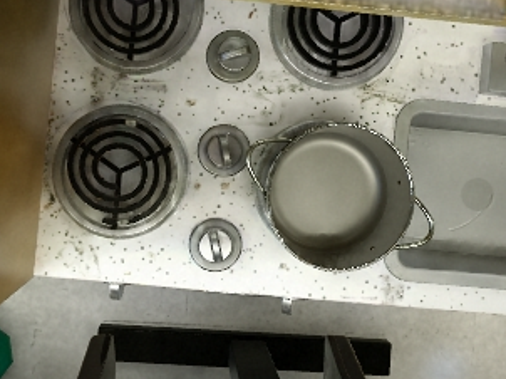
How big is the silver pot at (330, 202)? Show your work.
Real size ≈ 13.7 cm
Opposite edges: (269, 222), (407, 164)
Size in the image = √((407 − 269)² + (222 − 164)²) = 150 px
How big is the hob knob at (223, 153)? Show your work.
Real size ≈ 3.4 cm
Opposite edges: (223, 132), (223, 167)
Size in the image = 167 − 132 = 35 px
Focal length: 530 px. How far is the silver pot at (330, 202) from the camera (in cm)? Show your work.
Depth = focal length × real size ÷ size in the image = 530 × 13.7 ÷ 150 = 48.4 cm
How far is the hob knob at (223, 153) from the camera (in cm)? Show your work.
Depth = focal length × real size ÷ size in the image = 530 × 3.4 ÷ 35 = 51.5 cm
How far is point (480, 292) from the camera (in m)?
0.545
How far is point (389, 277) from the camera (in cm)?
54.2
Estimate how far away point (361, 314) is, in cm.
111.4
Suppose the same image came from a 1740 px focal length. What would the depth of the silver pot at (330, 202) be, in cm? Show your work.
Depth = focal length × real size ÷ size in the image = 1740 × 13.7 ÷ 150 = 158.9 cm
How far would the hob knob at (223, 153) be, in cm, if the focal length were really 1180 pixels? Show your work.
Depth = focal length × real size ÷ size in the image = 1180 × 3.4 ÷ 35 = 114.6 cm
